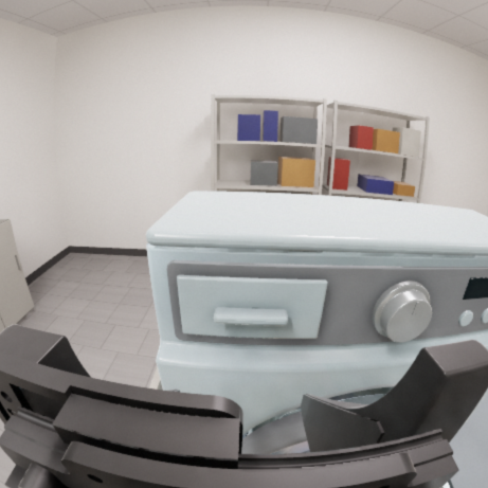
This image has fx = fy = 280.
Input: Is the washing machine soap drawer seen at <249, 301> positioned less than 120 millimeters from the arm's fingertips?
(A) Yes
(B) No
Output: (A) Yes
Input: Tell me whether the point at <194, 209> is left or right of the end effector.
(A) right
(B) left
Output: (B) left
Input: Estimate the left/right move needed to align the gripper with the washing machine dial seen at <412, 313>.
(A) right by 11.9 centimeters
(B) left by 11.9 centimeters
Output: (A) right by 11.9 centimeters
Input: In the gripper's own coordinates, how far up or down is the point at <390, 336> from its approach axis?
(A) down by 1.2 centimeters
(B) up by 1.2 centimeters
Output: (B) up by 1.2 centimeters
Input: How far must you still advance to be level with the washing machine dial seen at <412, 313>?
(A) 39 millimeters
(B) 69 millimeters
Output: (A) 39 millimeters
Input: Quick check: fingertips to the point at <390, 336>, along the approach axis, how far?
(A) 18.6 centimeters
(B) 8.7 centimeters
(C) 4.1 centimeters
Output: (C) 4.1 centimeters
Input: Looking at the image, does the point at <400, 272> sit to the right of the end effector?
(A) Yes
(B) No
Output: (A) Yes
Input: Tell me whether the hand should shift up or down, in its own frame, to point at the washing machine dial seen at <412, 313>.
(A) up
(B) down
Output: (A) up
